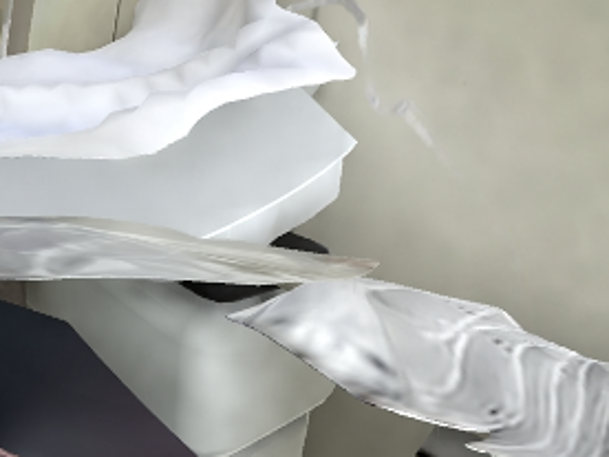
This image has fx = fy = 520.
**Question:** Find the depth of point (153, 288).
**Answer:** ~26.3 cm

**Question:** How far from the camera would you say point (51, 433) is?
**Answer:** ~17.8 cm

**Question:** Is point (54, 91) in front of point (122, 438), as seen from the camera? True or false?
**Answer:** false

